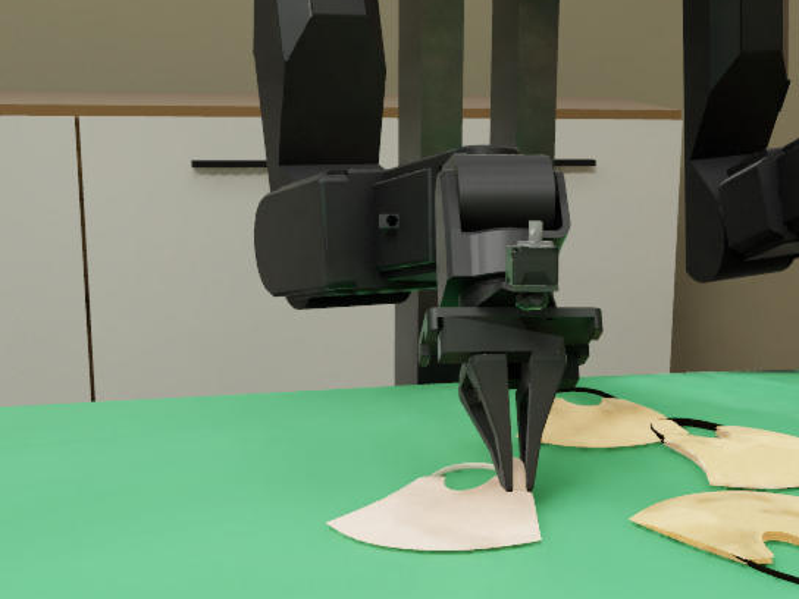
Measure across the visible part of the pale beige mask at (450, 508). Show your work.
True size: about 11.6 cm
Endpoints: (328, 524), (533, 498)
Apparent size = sqrt((533 - 328)^2 + (524 - 498)^2) = 207 px
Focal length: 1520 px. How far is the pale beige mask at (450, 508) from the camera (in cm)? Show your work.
Depth = focal length * true size / apparent size = 1520 * 11.6 / 207 = 85.2 cm
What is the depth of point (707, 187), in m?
1.433
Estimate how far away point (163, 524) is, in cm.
83.1
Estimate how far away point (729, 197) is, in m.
1.400
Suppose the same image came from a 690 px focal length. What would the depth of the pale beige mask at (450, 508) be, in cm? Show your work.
Depth = focal length * true size / apparent size = 690 * 11.6 / 207 = 38.7 cm
